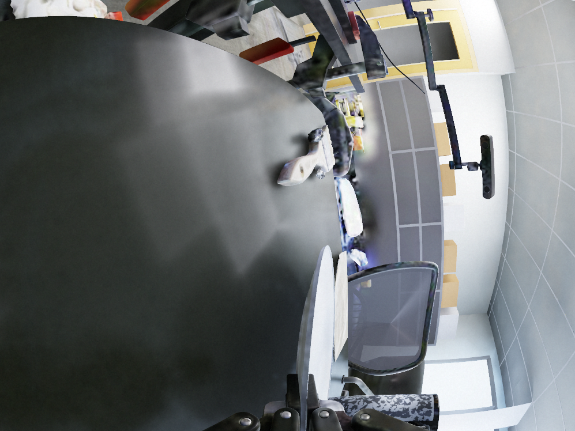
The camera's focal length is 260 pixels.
the depth at the paint brush located at x=319, y=148 in millimeters? 291 mm
the depth at the spot at x=142, y=329 in millimeters? 89 mm
the depth at the spot at x=273, y=125 in millimeters? 217 mm
